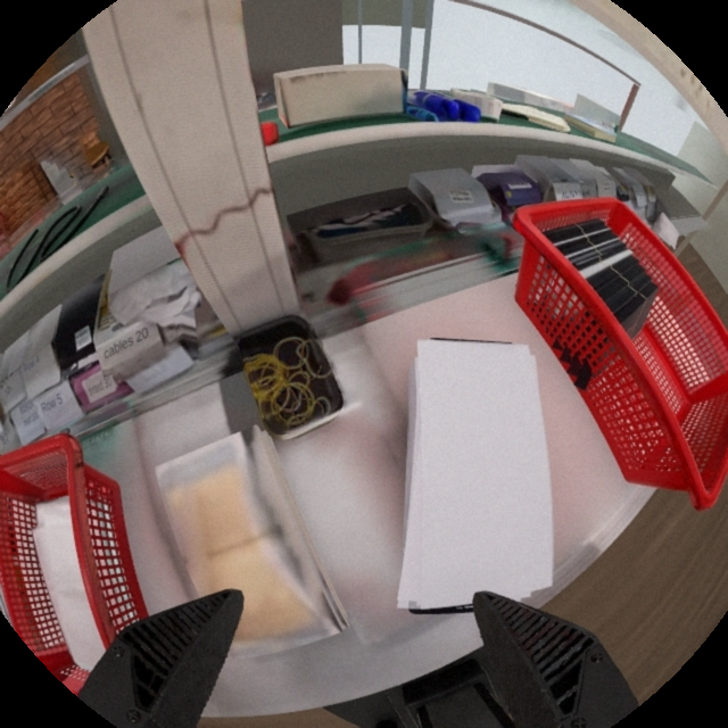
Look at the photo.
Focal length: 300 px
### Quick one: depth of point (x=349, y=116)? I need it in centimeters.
17.7 centimeters.

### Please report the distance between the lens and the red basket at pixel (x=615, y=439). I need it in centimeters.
22.5 centimeters.

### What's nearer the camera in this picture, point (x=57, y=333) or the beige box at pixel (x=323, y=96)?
The beige box at pixel (x=323, y=96).

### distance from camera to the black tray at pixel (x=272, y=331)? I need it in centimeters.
24.5 centimeters.

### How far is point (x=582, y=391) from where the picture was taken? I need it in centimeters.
24.2 centimeters.

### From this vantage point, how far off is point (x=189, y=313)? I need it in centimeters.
28.3 centimeters.

